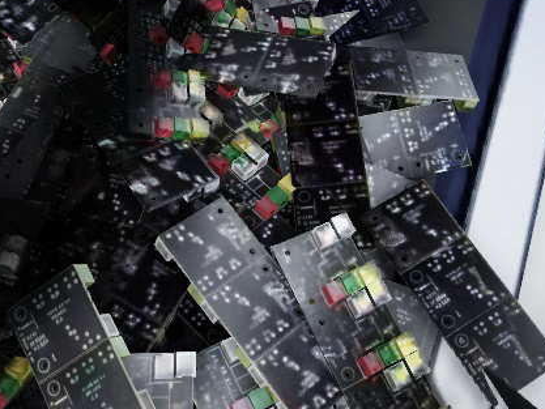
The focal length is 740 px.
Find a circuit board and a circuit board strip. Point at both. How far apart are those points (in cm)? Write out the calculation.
Circuit board: at (69, 329), depth ≈ 31.8 cm
Circuit board strip: at (490, 324), depth ≈ 34.3 cm
Gap across the image ≈ 18.7 cm
Depth gap = 34.3 − 31.8 = 2.5 cm
Total distance = √(gap across the image² + depth gap²) = √(18.7² + 2.5²) = 18.9 cm
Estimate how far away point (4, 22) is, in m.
0.454
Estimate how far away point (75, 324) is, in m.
0.317
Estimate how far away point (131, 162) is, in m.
0.366
